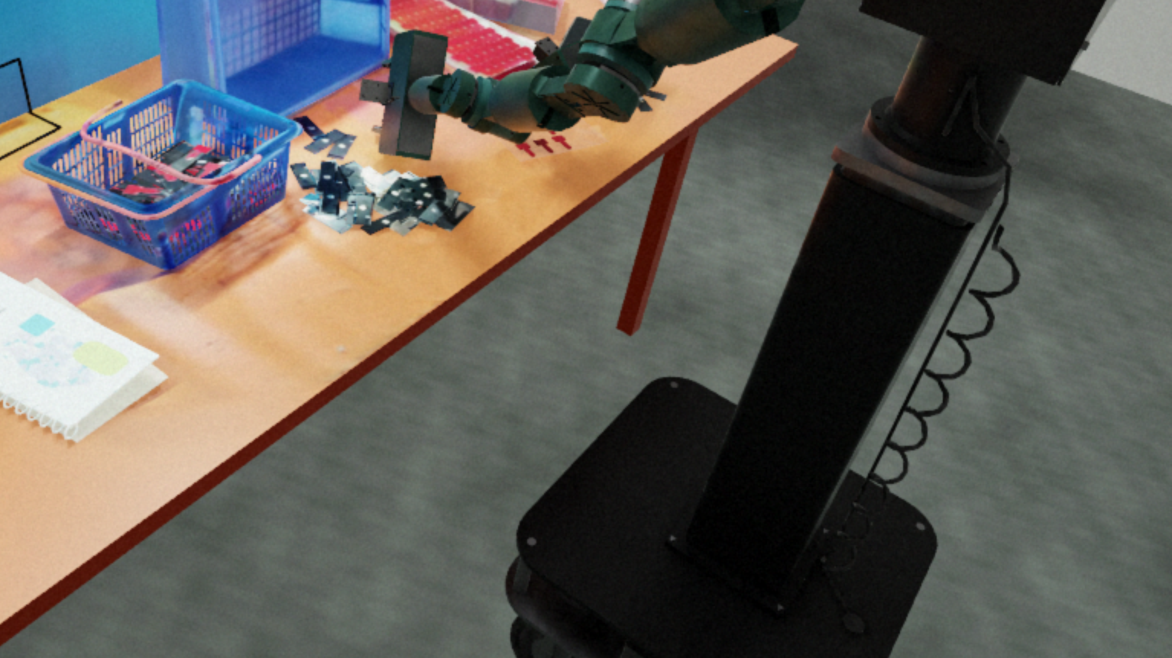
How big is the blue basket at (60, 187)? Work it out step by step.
Actual size: about 25.4 cm
Edge pixels: (72, 228), (265, 110)
Size in pixels = sqrt((265 - 72)^2 + (228 - 110)^2) = 226 px
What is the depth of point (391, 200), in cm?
123.2
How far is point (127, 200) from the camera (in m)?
1.01
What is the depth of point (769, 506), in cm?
122.3
